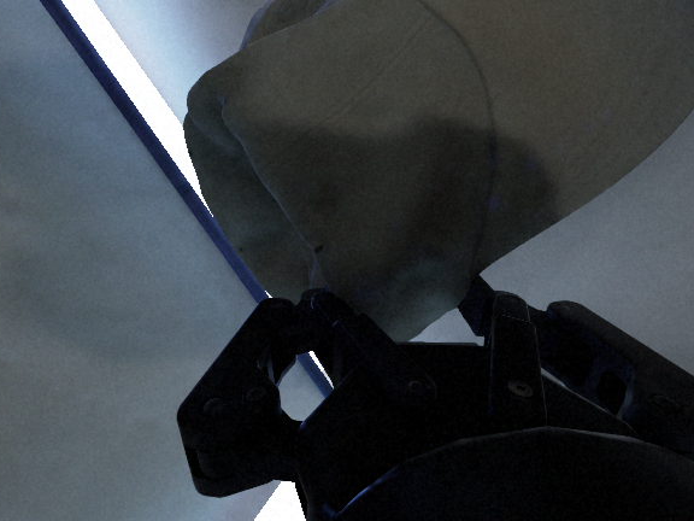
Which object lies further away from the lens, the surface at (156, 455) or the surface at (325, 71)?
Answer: The surface at (156, 455).
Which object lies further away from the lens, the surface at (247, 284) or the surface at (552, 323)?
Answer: The surface at (247, 284).
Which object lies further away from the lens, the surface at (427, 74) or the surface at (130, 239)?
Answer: The surface at (130, 239).
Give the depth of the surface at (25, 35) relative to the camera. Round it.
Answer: 28cm.
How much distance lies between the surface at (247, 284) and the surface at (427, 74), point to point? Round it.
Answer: 31cm.
